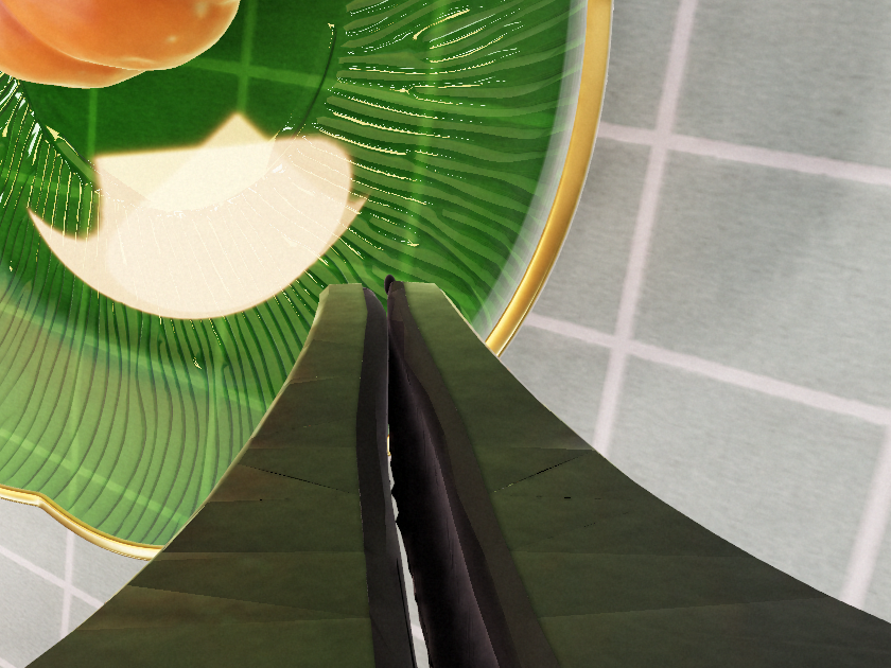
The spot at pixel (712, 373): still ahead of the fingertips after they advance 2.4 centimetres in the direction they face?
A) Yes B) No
A) Yes
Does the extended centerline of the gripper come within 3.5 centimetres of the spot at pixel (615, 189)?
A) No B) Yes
A) No
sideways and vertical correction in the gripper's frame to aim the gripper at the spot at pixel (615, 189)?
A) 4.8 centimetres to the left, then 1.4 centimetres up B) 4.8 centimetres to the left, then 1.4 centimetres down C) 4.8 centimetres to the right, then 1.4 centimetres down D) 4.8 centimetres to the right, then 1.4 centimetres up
C) 4.8 centimetres to the right, then 1.4 centimetres down
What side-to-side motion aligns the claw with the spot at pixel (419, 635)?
1.4 centimetres to the right
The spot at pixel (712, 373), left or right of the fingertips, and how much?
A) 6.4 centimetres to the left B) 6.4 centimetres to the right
B) 6.4 centimetres to the right
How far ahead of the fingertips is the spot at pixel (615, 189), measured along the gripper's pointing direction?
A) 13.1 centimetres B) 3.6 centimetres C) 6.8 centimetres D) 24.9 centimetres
C) 6.8 centimetres
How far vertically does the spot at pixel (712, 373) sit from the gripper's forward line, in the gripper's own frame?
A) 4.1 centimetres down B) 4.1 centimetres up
A) 4.1 centimetres down
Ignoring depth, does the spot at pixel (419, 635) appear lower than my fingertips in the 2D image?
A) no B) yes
B) yes
